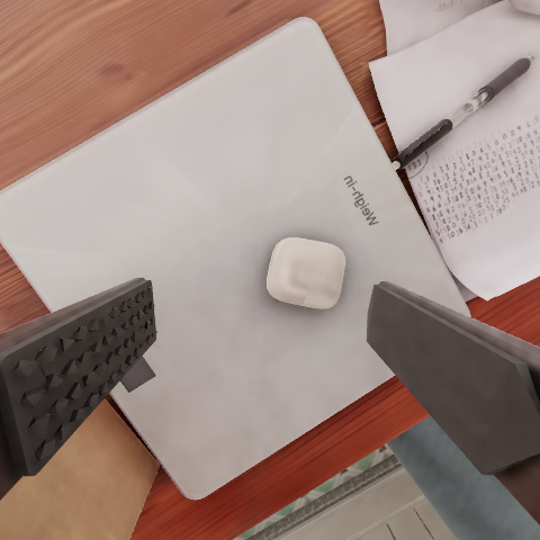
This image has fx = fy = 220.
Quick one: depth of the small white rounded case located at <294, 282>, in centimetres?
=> About 13.7 cm from the camera.
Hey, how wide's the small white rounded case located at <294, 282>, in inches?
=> Around 1.9 in, I'd say.
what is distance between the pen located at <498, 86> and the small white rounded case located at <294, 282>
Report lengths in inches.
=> 8.7 in or so.
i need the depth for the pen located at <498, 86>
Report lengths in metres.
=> The pen located at <498, 86> sits about 0.168 m away.
